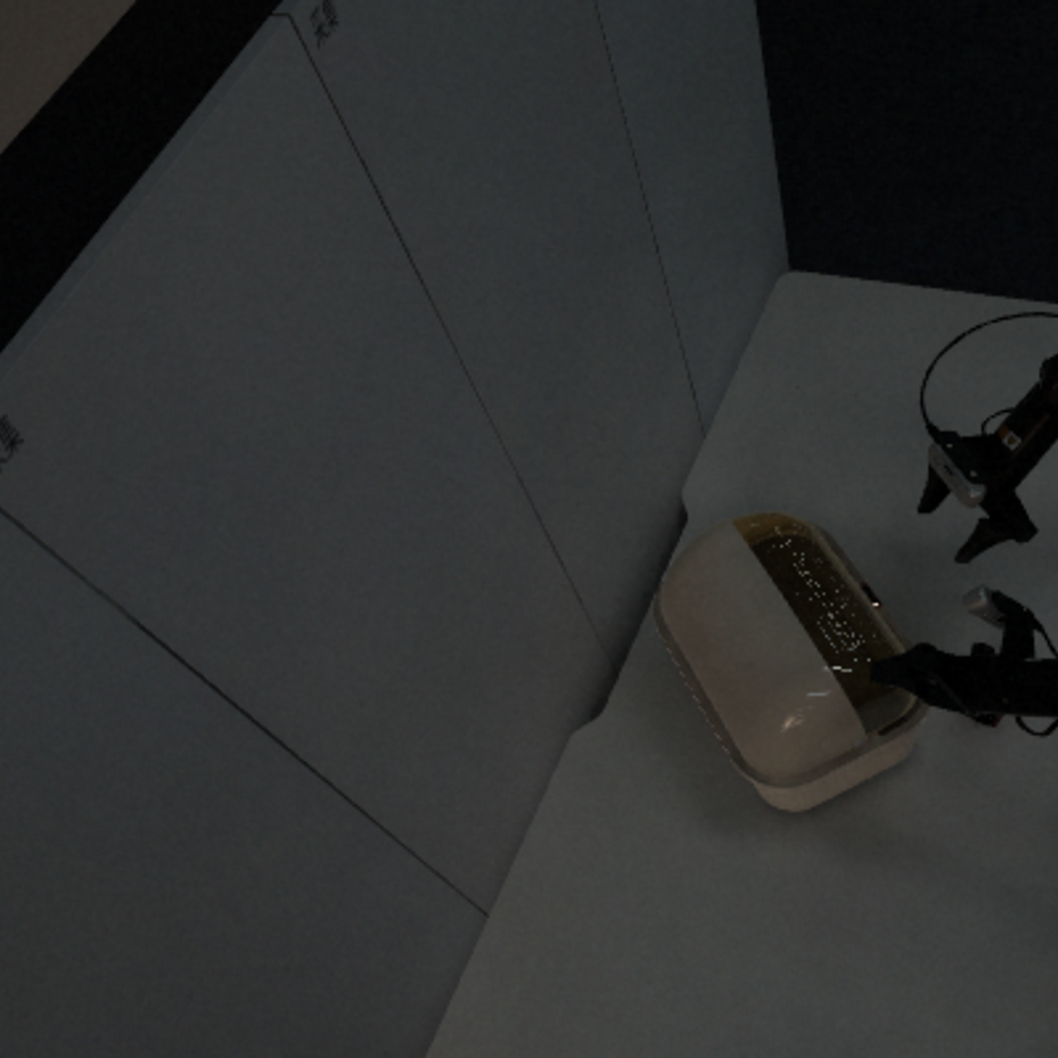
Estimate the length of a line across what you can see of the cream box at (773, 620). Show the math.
Actual size ≈ 37.3 cm
Edge pixels: (716, 523), (867, 780)
Apparent size = √((867 − 716)² + (780 − 523)²) = 298 px
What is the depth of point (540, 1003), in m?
1.41
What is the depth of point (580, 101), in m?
1.23
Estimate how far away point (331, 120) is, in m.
0.90
